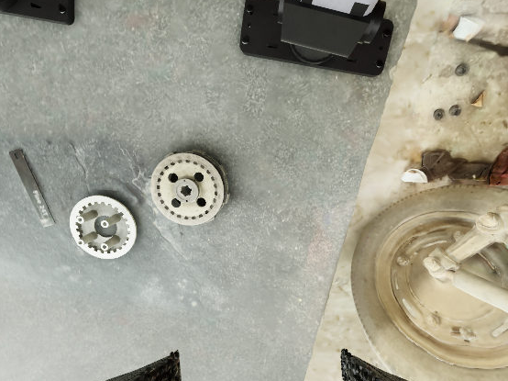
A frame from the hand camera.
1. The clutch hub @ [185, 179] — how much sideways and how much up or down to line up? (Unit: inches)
left by 4.7 / up by 4.9
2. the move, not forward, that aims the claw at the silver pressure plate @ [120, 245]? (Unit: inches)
left by 9.9 / up by 0.8
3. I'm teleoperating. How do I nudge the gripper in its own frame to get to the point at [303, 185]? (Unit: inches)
right by 2.1 / up by 4.7 / forward by 8.3
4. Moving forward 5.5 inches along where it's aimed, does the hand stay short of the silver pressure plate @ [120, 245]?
yes
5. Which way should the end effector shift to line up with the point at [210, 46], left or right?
left
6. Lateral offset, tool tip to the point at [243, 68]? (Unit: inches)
left by 1.4
